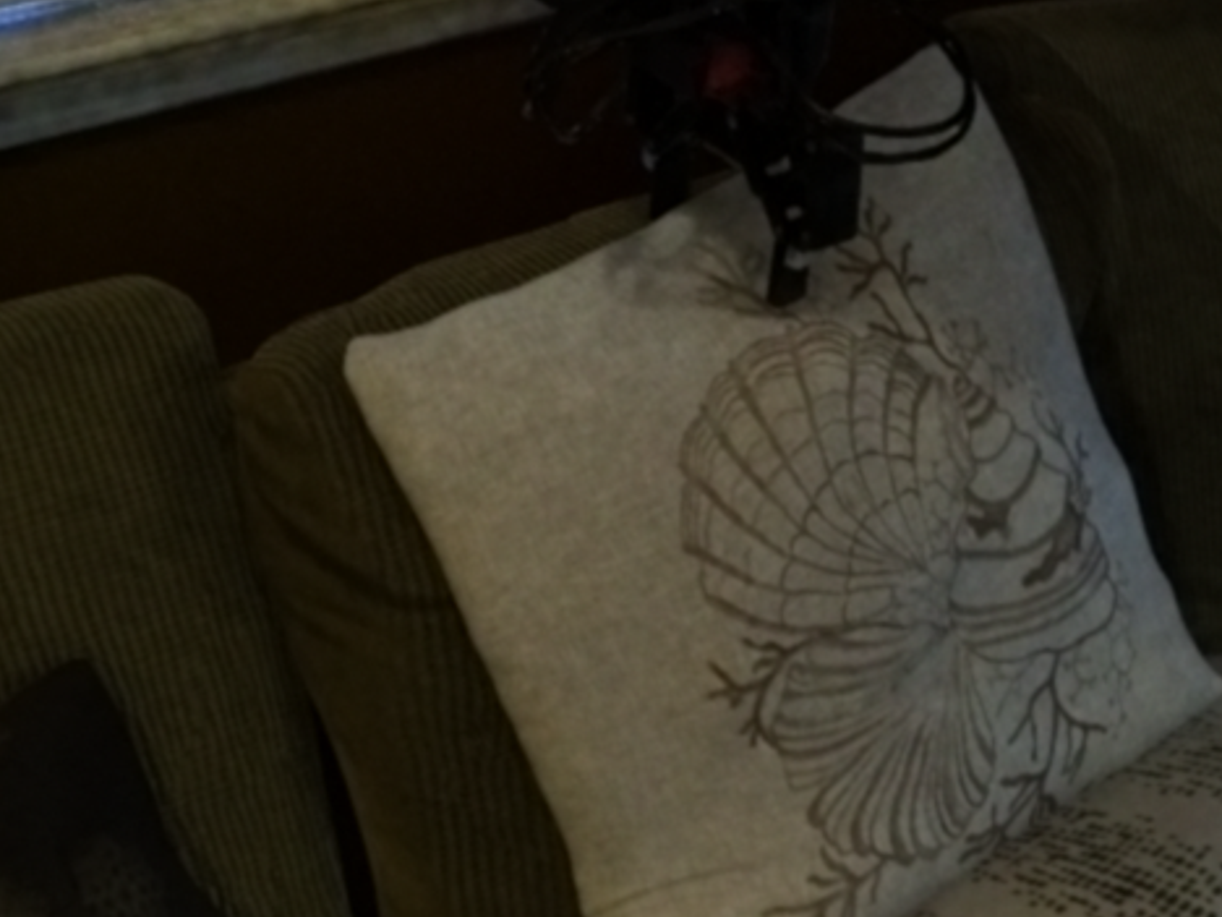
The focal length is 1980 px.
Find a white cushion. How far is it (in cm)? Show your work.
Pixel: (714, 563)
Endpoints: (658, 220), (949, 882)
Size in pixels = √((949 − 658)² + (882 − 220)²) = 723 px
Physical size ≈ 36.8 cm
Depth = focal length × physical size / size in pixels = 1980 × 36.8 / 723 = 100.8 cm
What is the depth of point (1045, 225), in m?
1.145
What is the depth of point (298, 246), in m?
1.342
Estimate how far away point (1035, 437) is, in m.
1.057
